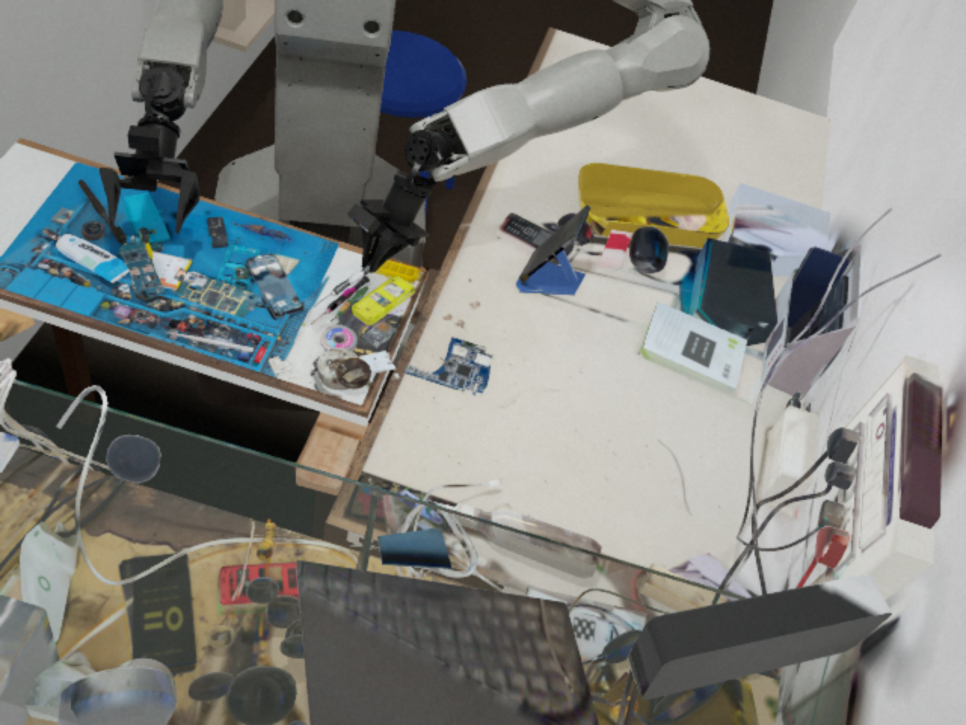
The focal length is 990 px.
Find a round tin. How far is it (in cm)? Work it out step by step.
Pixel: (328, 357)
Opposite edges: (328, 388), (342, 347)
Apparent span = √((342 − 328)² + (388 − 347)²) = 43 px
Actual span ≈ 6.9 cm
Distance = focal length × actual span ÷ apparent span = 990 × 6.9 ÷ 43 = 158.9 cm
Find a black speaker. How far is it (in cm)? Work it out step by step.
Pixel: (791, 633)
Opposite edges: (629, 663), (885, 601)
Apparent span = √((885 − 629)² + (663 − 601)²) = 263 px
Actual span ≈ 27.3 cm
Distance = focal length × actual span ÷ apparent span = 990 × 27.3 ÷ 263 = 102.8 cm
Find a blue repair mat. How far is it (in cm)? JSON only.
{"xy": [29, 252], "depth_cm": 156.5}
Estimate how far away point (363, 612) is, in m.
1.01
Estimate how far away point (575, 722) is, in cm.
98.2
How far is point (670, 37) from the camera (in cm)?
154.6
